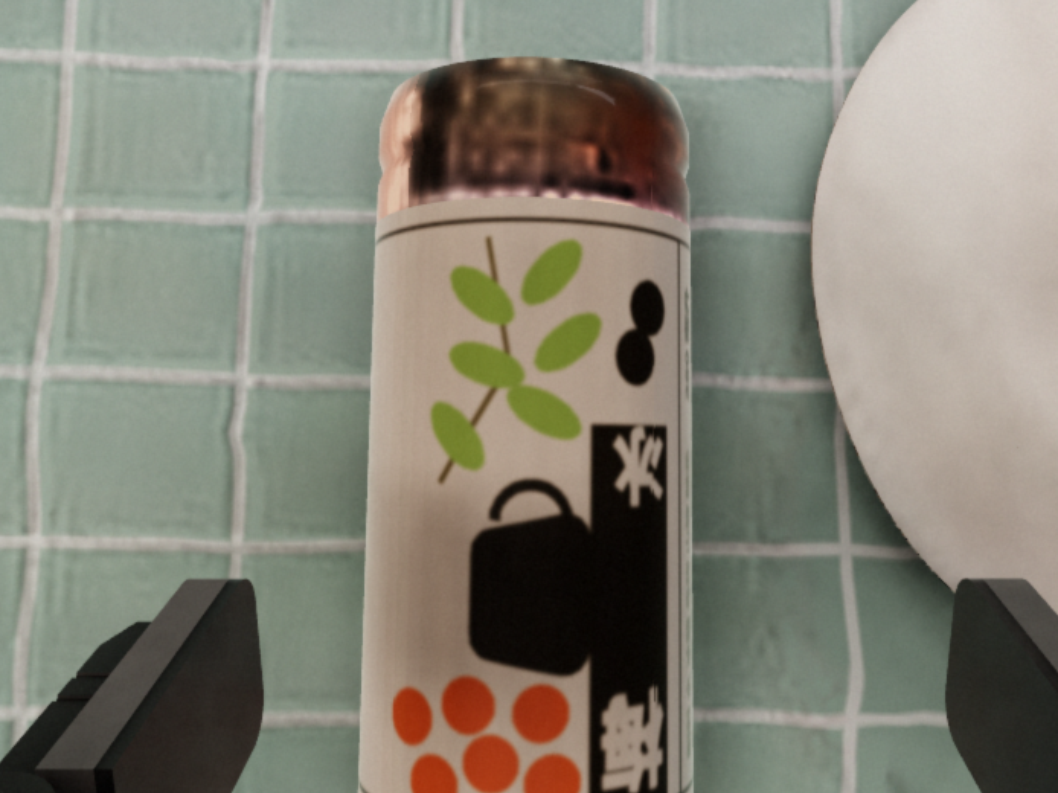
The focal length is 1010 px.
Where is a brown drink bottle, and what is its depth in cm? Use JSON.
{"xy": [564, 337], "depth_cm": 17.2}
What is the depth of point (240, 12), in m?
0.242
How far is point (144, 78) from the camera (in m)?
0.240
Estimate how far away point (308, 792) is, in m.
0.221
